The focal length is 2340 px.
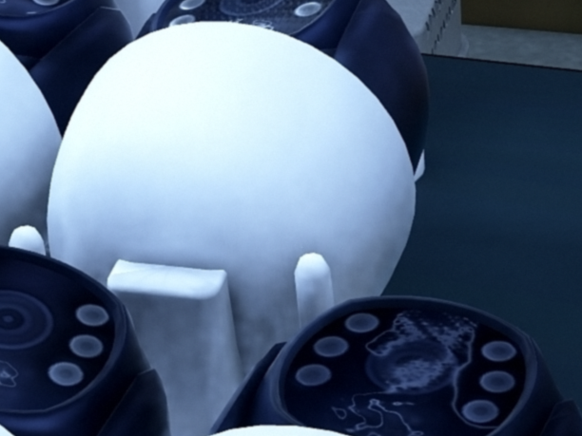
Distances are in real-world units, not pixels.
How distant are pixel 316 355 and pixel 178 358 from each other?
0.100m

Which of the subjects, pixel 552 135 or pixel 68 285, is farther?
pixel 552 135

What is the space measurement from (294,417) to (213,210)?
0.397 feet

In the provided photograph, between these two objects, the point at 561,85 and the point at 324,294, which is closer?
the point at 324,294

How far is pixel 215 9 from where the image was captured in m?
0.784

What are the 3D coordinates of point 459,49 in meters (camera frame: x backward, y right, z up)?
(-2.144, 0.154, 0.154)

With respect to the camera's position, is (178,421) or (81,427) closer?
(81,427)

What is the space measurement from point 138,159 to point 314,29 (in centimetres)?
8.8

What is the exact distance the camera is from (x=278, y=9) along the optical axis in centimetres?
77.2

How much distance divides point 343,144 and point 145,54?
0.070 m

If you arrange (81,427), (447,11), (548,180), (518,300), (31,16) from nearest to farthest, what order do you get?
(81,427) < (31,16) < (518,300) < (548,180) < (447,11)

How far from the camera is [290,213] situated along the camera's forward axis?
2.276 ft

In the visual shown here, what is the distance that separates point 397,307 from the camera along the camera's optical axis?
62.1 cm

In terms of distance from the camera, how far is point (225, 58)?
71.5 centimetres

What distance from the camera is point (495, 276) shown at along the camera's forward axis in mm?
931

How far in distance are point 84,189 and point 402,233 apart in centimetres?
10.4

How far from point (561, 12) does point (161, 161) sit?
1955 millimetres

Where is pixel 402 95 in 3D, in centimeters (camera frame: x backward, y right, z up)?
(-76.1, 3.6, 4.0)

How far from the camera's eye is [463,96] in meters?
1.043

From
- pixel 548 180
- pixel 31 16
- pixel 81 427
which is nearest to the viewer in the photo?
pixel 81 427

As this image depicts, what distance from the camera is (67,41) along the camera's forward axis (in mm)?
787

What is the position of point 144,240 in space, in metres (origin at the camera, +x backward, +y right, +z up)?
(-0.694, -0.044, -0.007)

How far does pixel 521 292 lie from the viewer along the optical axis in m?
0.922
